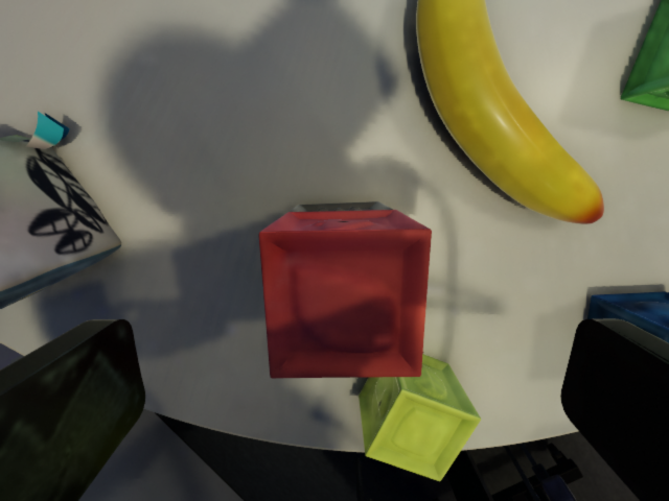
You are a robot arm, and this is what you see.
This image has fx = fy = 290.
From the camera, how far is the yellow banana at (454,36) in centimetres? Number only. -> 13.8
How far from the camera would you say the red block at (352,290) is in centimetres? Number only. -> 9.4
Determine whether the spot at pixel (522,349) is positioned at a distance of less than 18cm from the camera. Write 1 for yes and 0 for no. -> 0
Depth to the yellow-green block at (427,405), please. Report lengths in centimetres. Number only. -> 17.4
How far do you reckon the yellow banana at (454,36) is from the red block at (352,290) in centimetres? Number only. -> 13.4
Depth order question: does the spot at pixel (63,316) come after the spot at pixel (429,449) going away from the camera? Write 1 for yes and 0 for no. -> 1
How far does the spot at pixel (604,229) lie from the point of view of this shot in centimetres? Number only. -> 19.8
Along the viewing direction, how far away is the spot at pixel (87,8) in centimetres? Number only. -> 16.5
